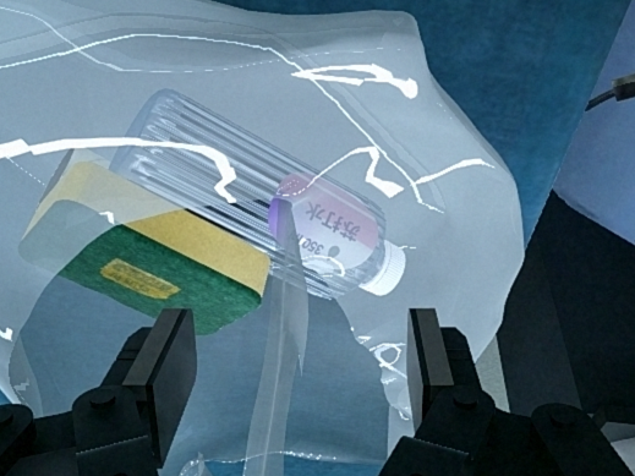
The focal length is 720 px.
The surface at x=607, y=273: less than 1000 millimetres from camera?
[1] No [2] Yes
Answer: [2]
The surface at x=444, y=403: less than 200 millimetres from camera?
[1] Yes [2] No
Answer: [1]
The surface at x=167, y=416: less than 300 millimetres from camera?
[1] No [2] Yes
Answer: [2]
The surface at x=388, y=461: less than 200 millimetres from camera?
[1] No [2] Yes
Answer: [2]
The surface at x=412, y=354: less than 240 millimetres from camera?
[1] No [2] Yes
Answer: [2]
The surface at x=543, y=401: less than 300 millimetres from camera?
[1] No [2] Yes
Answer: [1]
